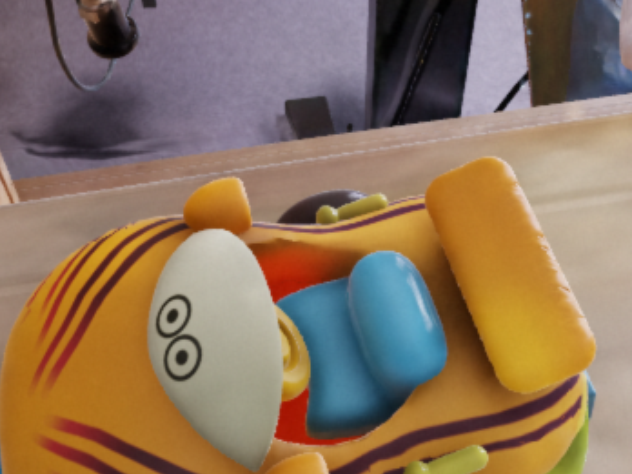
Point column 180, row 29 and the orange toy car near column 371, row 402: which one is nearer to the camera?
orange toy car near column 371, row 402

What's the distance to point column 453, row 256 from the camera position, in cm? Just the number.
21.9

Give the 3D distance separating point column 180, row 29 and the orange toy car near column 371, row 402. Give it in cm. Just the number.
178.7

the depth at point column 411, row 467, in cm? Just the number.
20.9

